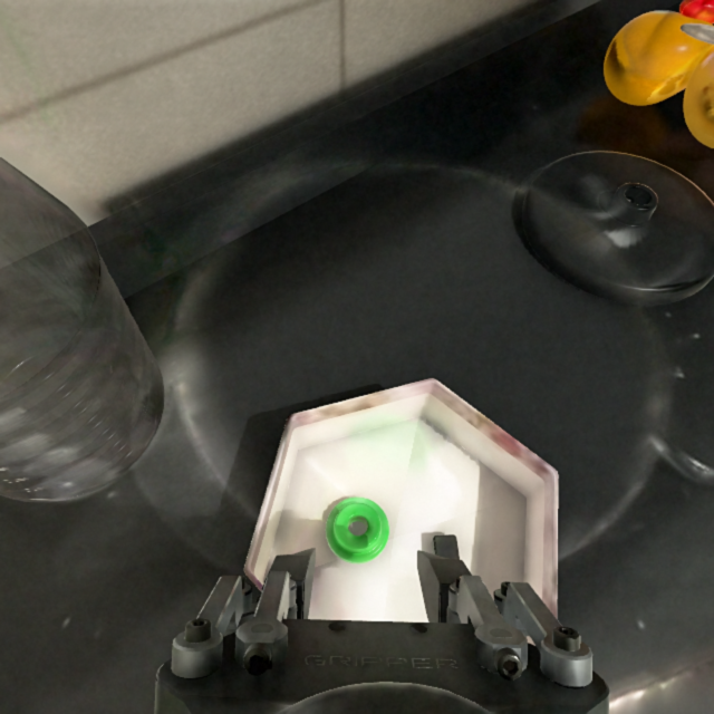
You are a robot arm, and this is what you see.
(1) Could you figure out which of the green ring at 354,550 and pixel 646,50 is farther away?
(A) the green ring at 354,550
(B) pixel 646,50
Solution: (B)
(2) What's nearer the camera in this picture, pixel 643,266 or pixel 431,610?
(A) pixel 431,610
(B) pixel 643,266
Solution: (A)
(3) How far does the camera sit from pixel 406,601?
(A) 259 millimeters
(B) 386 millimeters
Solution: (A)
